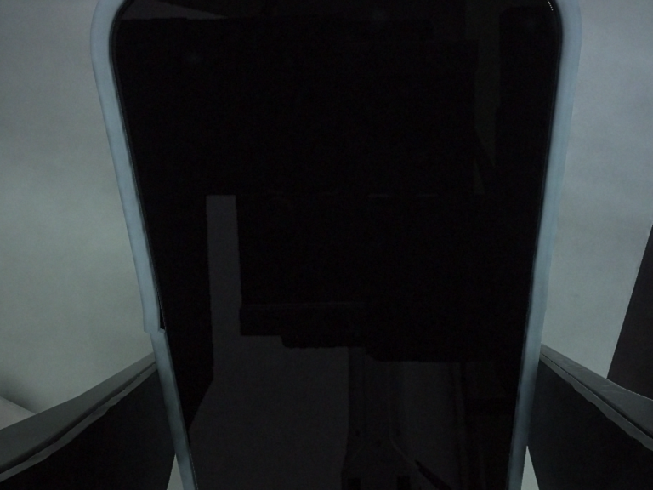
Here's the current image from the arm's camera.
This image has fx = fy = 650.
> Camera-to-point at (147, 365) range in centimetres? No need to be exact. Reply in plain English.
The camera is separated from the point at (147, 365) by 13 centimetres.
> How far do you reckon the point at (323, 108) is from the point at (147, 365) in centimetres? No need to be exact. Reply in plain English.
From the point at (323, 108) to the point at (147, 365) it is 6 centimetres.
> Is the point at (102, 43) less than 4 centimetres away from where the picture was taken?
No
> Looking at this photo, what's the depth of the point at (149, 105) in centimetres? No need to be exact. Reply in plain English.
The point at (149, 105) sits 10 centimetres from the camera.
> Looking at this photo, what's the depth of the point at (88, 441) in centimetres? No need to be exact. Reply in plain English.
Along the camera's viewing axis, the point at (88, 441) is 10 centimetres out.
> What distance is the point at (474, 139) from the camera at in centimetres? No need to be exact. Reply in plain English.
The photo places the point at (474, 139) at a depth of 10 centimetres.
> the depth at the point at (323, 108) in centimetres? No need to be exact. Reply in plain English.
Relative to the camera, the point at (323, 108) sits at a depth of 10 centimetres.
> Please report the distance between the lens and the point at (152, 220). Give it in centimetres. No need to be exact. Reply in plain English.
Along the camera's viewing axis, the point at (152, 220) is 11 centimetres out.
